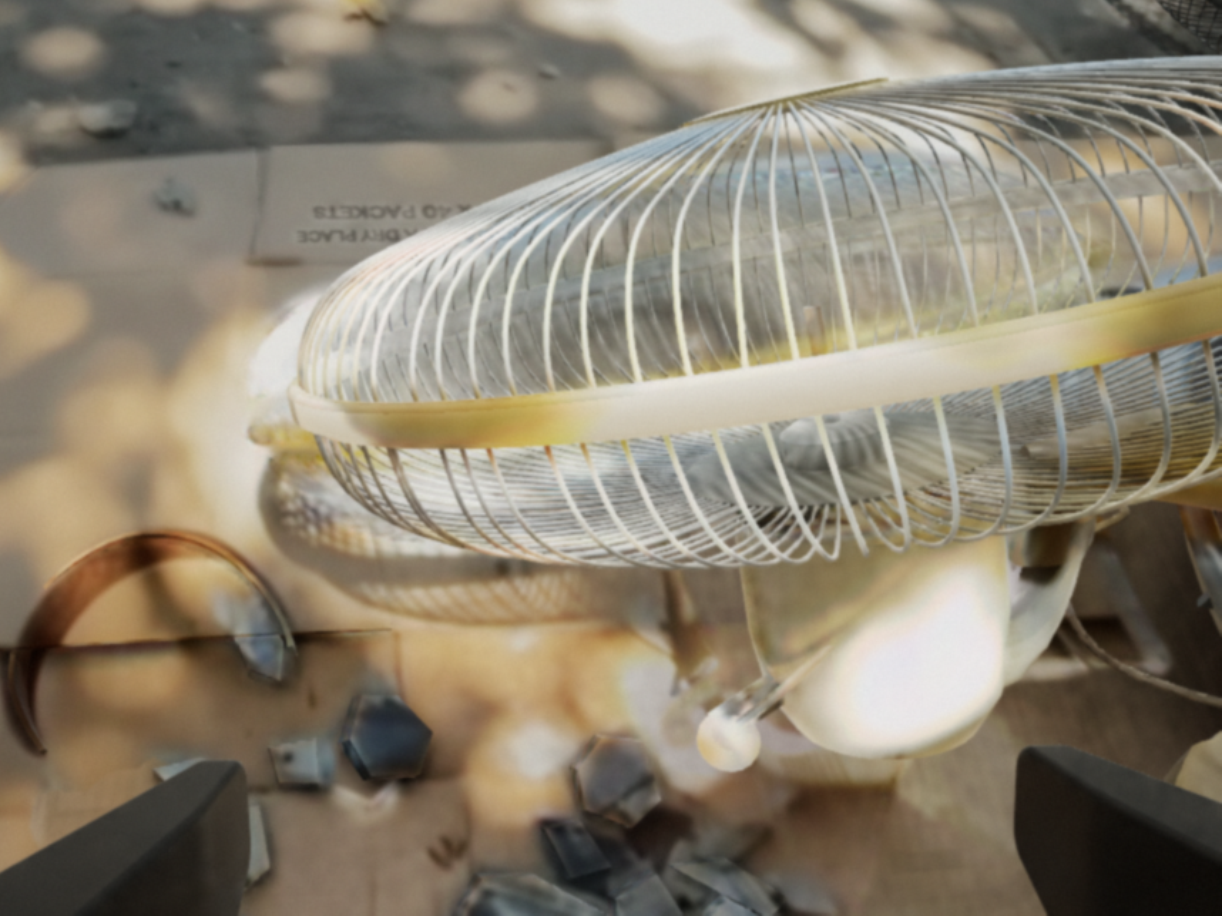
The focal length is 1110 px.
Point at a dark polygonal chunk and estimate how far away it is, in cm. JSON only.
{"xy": [366, 731], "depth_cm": 57.3}
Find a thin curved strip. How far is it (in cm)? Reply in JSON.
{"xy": [265, 591], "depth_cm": 62.1}
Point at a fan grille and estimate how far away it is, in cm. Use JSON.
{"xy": [876, 546], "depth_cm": 46.6}
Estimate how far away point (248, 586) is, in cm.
62.9
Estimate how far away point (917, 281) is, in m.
0.790
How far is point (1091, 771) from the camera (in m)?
0.093
